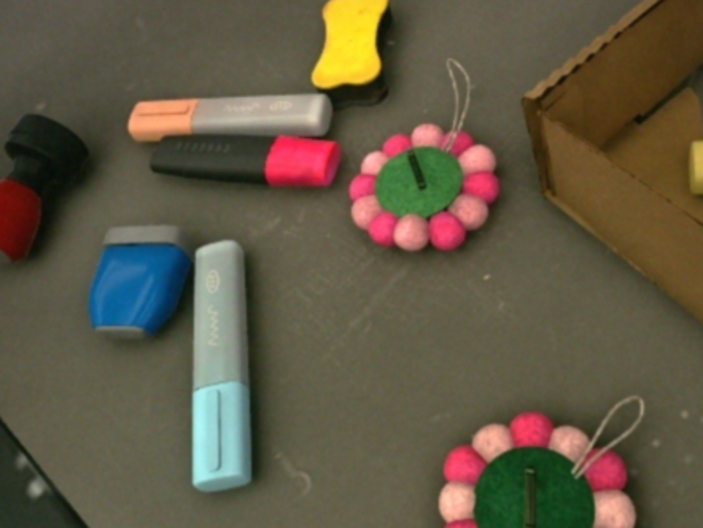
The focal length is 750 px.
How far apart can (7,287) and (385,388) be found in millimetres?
226

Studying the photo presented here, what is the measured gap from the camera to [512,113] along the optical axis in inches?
14.89

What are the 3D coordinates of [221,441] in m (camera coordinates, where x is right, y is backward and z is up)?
(-0.053, -0.307, -0.073)

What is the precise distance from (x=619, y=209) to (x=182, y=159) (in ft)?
0.753

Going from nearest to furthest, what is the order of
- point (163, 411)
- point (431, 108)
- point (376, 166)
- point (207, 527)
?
point (207, 527)
point (163, 411)
point (376, 166)
point (431, 108)

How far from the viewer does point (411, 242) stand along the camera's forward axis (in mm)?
337

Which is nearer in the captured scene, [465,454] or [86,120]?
[465,454]

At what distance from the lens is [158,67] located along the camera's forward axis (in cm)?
47.7

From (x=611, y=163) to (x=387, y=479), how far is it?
0.150 meters

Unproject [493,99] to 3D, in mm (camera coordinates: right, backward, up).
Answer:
(74, -387, 86)

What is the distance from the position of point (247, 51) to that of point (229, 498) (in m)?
0.274

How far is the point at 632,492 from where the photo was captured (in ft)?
0.882

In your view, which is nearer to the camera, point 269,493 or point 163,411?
point 269,493

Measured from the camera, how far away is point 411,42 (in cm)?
42.7

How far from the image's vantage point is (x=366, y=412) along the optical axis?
314mm

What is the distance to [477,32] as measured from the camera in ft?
1.365

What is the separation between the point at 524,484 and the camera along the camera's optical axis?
26.1cm

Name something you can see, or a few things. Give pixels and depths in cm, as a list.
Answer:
- light blue highlighter pen (226, 323): 33.8 cm
- pink flower ornament (462, 166): 35.2 cm
